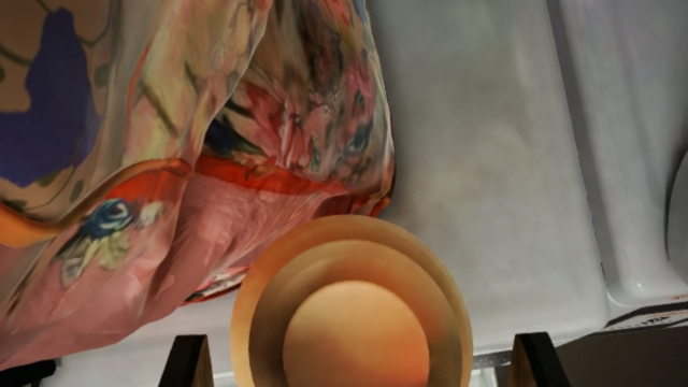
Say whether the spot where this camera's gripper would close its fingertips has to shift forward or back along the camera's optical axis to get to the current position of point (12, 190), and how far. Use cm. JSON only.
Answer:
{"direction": "back", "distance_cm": 4.6}

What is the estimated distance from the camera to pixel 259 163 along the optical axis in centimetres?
27.2

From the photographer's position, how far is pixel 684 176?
0.40 meters

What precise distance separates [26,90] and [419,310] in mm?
114

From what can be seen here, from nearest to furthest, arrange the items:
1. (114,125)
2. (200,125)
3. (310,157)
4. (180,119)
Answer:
(114,125) < (180,119) < (200,125) < (310,157)

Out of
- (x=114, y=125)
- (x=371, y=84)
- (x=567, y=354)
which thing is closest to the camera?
(x=114, y=125)

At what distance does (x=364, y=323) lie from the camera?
0.499ft

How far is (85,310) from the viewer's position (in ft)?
0.73

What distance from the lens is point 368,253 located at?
174 mm

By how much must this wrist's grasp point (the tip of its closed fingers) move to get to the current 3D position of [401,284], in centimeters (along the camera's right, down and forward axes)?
(1.1, -1.2, 1.9)

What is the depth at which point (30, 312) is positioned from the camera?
0.16 meters

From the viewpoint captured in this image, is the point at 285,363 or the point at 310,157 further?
the point at 310,157

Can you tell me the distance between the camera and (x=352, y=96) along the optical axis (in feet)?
1.10

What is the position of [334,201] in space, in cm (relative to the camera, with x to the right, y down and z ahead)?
(-0.6, 0.5, 39.5)

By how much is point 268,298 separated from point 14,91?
0.294ft

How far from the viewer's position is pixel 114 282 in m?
0.22

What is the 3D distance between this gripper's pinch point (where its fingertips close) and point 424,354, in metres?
0.01

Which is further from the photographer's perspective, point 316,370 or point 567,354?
point 567,354

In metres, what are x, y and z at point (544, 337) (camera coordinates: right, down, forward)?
(0.045, 0.032, 0.139)

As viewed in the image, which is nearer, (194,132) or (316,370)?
(316,370)

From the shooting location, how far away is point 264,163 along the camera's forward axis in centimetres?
27.4

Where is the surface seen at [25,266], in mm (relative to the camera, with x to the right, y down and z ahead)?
(-68, 15, 131)

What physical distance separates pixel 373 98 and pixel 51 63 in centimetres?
26.3

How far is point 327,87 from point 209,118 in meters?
0.12

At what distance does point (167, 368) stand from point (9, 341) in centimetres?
5.6

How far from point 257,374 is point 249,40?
4.27 inches

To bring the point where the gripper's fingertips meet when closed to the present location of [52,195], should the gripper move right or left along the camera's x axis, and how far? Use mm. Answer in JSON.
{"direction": "left", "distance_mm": 60}
